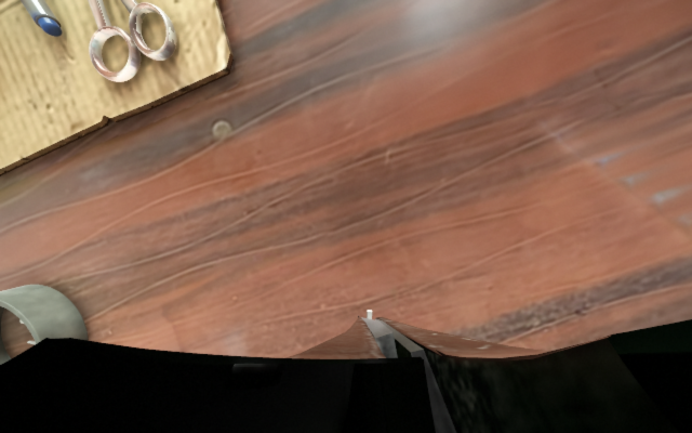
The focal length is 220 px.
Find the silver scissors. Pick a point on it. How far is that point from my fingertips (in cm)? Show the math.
Where the fingertips would meet: at (369, 315), depth ≈ 8.8 cm
Silver scissors: at (101, 38), depth ≈ 11.9 cm
Forward = object depth − fingertip depth = 11.9 − 8.8 = 3.1 cm
Right of the fingertips ≈ -14.2 cm
Down from the fingertips ≈ -13.6 cm
Straight-line distance = √(forward² + right² + down²) = √(3.1² + (-14.2)² + (-13.6)²) = 19.9 cm
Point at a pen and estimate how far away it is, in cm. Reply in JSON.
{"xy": [38, 8], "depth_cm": 11.6}
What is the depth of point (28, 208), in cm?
14.0
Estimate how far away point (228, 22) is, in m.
0.12
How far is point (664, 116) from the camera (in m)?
0.10
